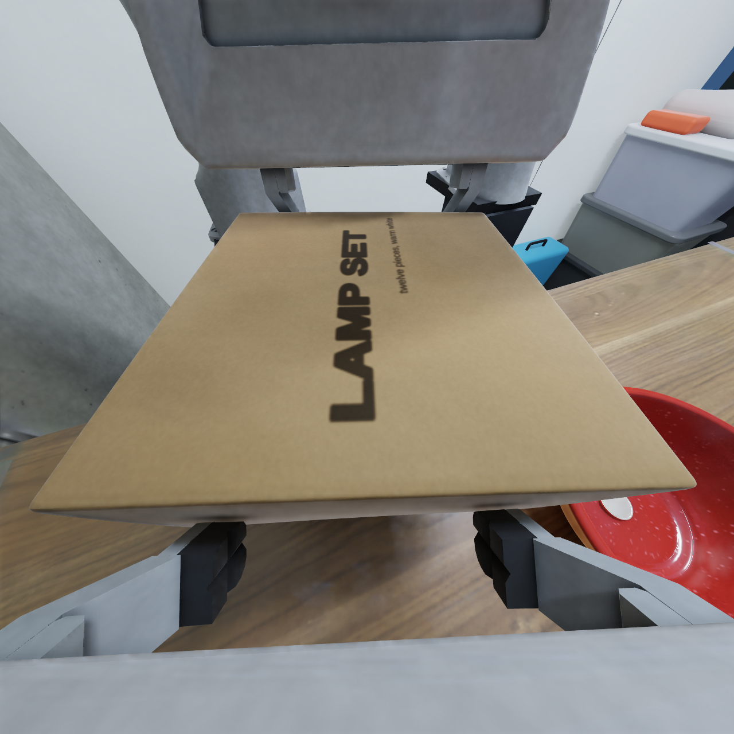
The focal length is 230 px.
The point at (303, 543) farther than the point at (187, 726) by? Use millimetres.
153 millimetres
The point at (57, 452) farther than the cardboard box located at (279, 381) by? Use millimetres.
145 millimetres
The point at (676, 370) farther than the point at (512, 671) by? Use millimetres.
242 millimetres
The point at (668, 392) farther than the point at (559, 354) by? Use millimetres.
178 millimetres
How long would a straight line from the cardboard box located at (279, 381) to the point at (512, 671) be? Use millimetres.
67 millimetres
how far away is the point at (668, 392) from the point at (187, 726)
Use millimetres.
418 millimetres
